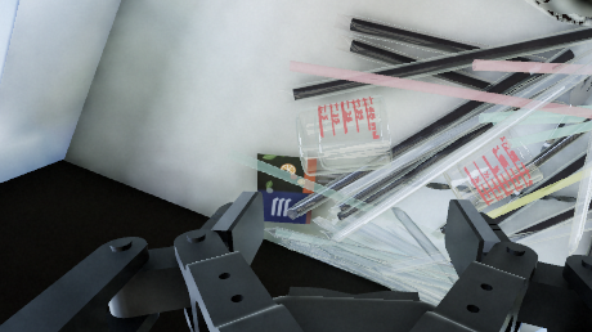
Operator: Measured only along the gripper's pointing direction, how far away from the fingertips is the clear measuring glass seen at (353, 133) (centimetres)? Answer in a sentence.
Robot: Looking down the gripper's axis, the fingertips are behind the clear measuring glass seen at (353, 133) by 5.9 cm.
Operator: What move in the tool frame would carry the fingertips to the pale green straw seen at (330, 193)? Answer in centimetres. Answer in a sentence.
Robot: In the end effector's own frame, reaching the pale green straw seen at (330, 193) takes a move of 1.8 cm left, 2.7 cm down and 9.2 cm forward.
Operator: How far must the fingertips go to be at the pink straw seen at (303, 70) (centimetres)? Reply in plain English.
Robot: Distance from the fingertips to the pink straw seen at (303, 70): 9.4 cm.
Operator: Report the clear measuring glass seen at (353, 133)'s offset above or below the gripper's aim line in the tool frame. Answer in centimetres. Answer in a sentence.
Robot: Looking through the wrist camera, the vertical separation between the gripper's forward line and the clear measuring glass seen at (353, 133) is 2.2 cm up.
